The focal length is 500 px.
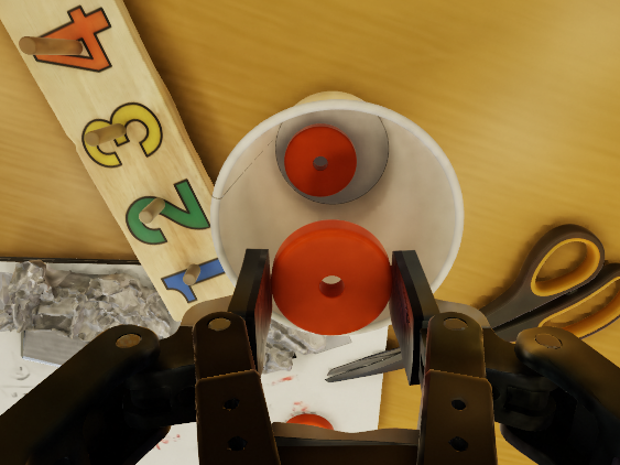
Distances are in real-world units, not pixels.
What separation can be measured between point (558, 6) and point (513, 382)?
209 mm

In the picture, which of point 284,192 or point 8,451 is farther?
point 284,192

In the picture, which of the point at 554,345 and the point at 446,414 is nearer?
the point at 446,414

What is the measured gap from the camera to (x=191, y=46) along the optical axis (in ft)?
0.83

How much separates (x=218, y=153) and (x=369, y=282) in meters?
0.15

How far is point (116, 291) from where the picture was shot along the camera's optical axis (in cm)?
29.1

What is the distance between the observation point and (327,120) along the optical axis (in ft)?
0.85

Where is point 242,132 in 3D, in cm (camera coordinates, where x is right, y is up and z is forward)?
(-3.6, 5.4, 27.1)

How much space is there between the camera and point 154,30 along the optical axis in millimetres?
250

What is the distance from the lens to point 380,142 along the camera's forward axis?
0.26 m

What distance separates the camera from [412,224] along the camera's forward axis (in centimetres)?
21.6

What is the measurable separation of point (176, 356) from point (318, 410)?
0.25 meters

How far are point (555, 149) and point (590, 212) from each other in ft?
0.15

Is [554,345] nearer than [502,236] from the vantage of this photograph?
Yes

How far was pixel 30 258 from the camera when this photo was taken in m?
0.30

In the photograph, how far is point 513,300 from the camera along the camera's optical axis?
0.975 ft

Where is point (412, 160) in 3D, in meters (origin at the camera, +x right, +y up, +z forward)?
(0.044, 0.031, 0.217)
